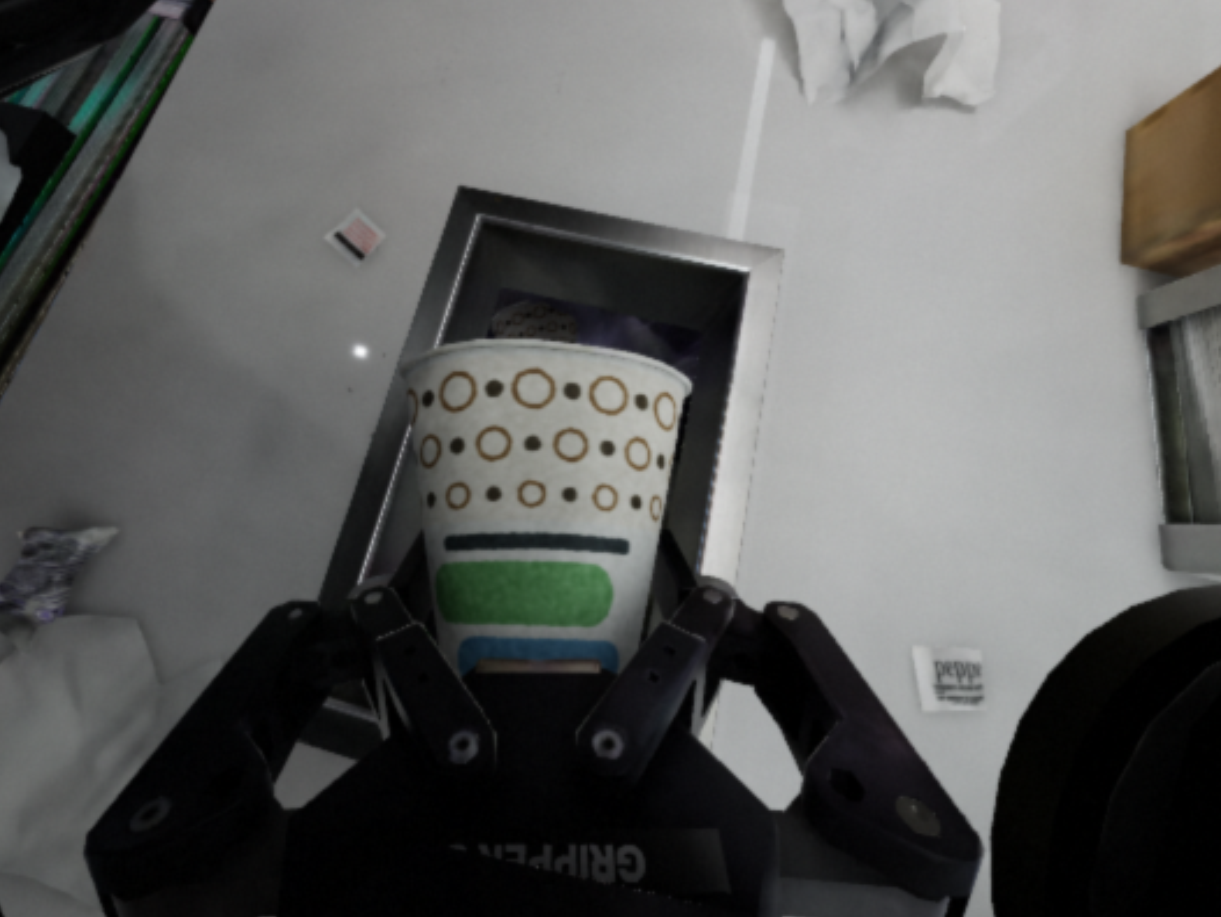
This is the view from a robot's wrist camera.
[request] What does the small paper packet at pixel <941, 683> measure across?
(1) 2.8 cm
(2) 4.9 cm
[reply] 1
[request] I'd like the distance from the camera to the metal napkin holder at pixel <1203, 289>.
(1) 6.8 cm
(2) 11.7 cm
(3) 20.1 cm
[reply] 3
